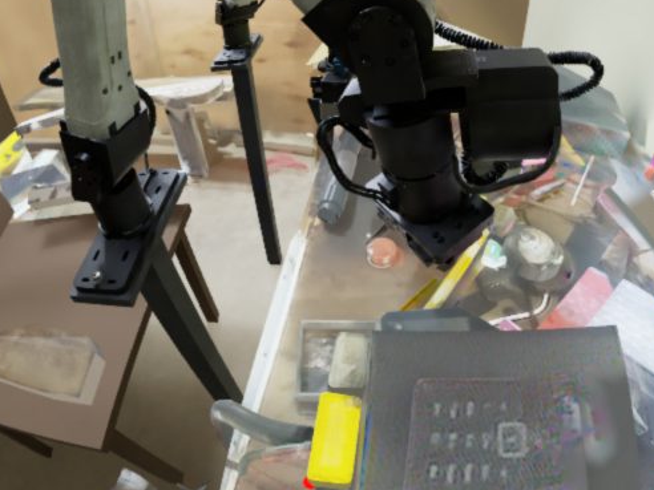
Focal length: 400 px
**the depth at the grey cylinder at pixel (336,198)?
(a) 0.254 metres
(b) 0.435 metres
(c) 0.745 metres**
b

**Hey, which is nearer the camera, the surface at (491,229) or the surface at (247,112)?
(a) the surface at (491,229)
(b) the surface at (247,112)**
a

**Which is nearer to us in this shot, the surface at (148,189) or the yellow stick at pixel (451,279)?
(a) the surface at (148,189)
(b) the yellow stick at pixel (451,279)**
b

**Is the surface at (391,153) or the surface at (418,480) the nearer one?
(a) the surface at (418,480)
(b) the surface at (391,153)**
a

